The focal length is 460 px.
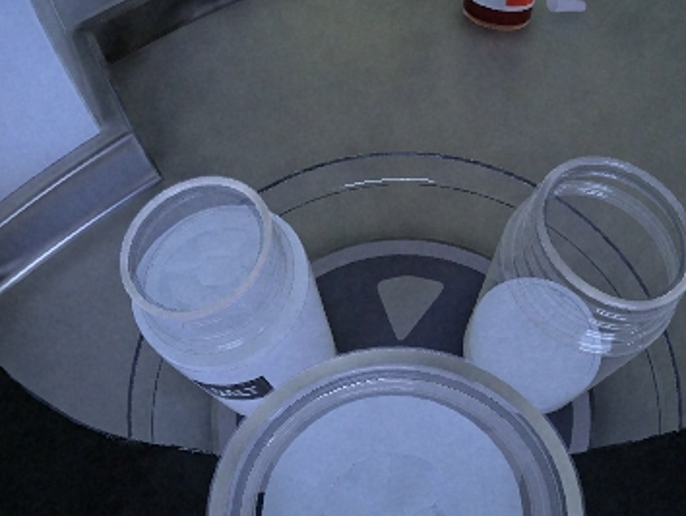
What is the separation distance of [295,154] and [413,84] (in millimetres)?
92

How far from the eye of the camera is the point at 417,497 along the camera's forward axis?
0.297 feet

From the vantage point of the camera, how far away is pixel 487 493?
0.295ft

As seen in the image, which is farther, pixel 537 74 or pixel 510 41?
pixel 510 41

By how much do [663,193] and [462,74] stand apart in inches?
8.44

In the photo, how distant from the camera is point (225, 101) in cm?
28.6

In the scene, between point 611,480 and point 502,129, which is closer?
point 611,480

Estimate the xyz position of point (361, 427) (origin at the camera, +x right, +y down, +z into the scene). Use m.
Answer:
(0.004, 0.039, 0.101)

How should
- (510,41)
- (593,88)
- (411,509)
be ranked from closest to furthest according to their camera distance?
1. (411,509)
2. (593,88)
3. (510,41)

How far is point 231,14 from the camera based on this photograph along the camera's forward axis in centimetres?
34.9

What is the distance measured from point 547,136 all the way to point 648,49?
170mm

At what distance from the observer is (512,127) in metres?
0.26

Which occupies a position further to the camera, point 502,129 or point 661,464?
point 502,129

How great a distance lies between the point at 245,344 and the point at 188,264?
29 mm

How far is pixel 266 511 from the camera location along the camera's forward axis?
0.306 ft

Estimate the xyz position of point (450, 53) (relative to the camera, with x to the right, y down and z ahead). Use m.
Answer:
(0.073, -0.143, 0.296)

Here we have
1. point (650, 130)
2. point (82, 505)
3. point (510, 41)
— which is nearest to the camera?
point (82, 505)

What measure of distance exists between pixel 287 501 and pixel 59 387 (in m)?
0.16

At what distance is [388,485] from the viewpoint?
9.4cm

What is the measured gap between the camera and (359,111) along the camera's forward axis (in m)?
0.27

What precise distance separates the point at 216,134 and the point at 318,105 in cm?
6.6

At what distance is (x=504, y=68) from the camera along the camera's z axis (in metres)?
0.28

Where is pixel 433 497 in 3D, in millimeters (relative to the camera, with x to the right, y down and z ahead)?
(18, 52, 90)
